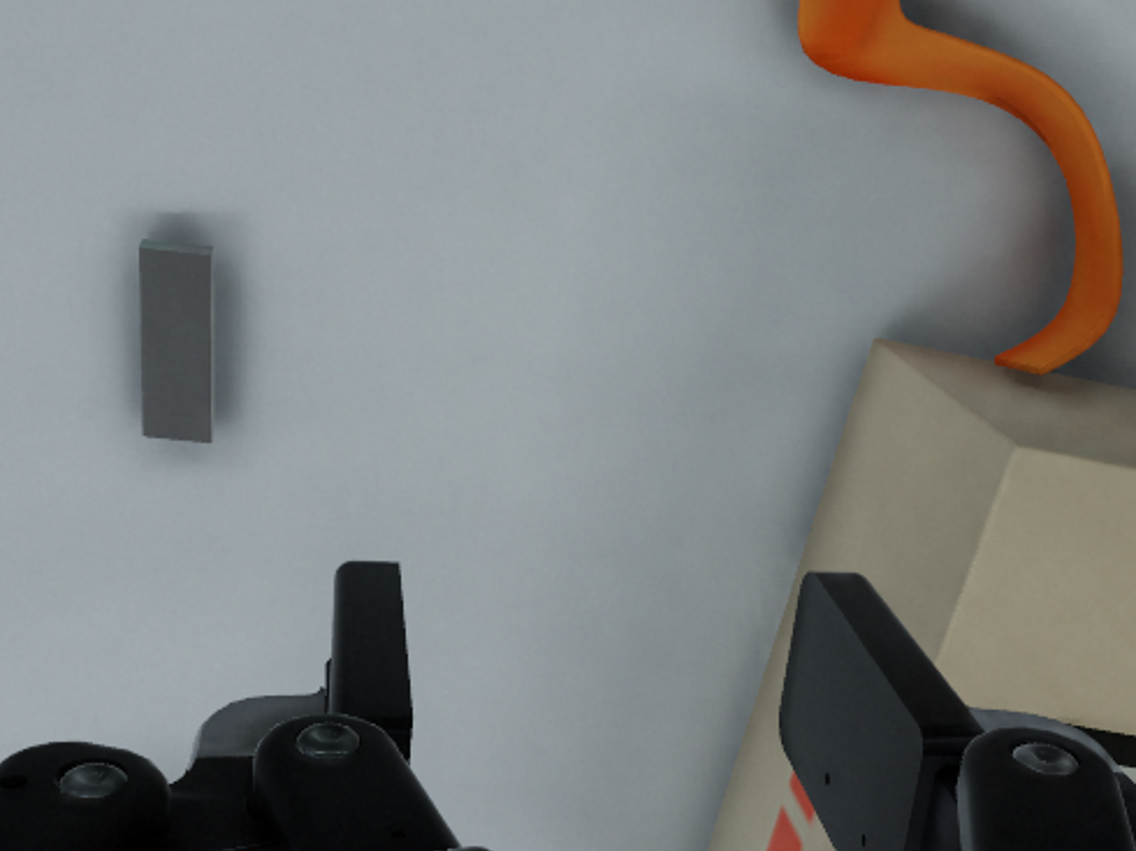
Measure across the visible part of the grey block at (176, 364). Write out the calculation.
Physical size ≈ 3.4 cm
Endpoints: (176, 243), (176, 440)
Apparent size = 440 - 243 = 197 px
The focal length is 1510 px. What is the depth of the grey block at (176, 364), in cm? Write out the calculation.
Depth = focal length × physical size / apparent size = 1510 × 3.4 / 197 = 26.1 cm
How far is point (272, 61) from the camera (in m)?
0.246
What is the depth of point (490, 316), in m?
0.263
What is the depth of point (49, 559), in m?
0.276
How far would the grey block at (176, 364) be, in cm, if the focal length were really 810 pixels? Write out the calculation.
Depth = focal length × physical size / apparent size = 810 × 3.4 / 197 = 14.0 cm
